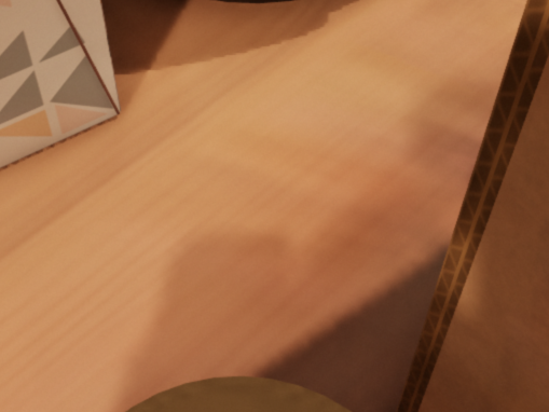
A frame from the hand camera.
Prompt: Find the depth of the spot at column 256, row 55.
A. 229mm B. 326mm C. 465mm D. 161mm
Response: B

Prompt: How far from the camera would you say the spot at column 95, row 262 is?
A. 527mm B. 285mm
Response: B

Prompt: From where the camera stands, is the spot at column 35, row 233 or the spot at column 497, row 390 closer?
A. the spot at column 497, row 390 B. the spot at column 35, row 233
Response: A

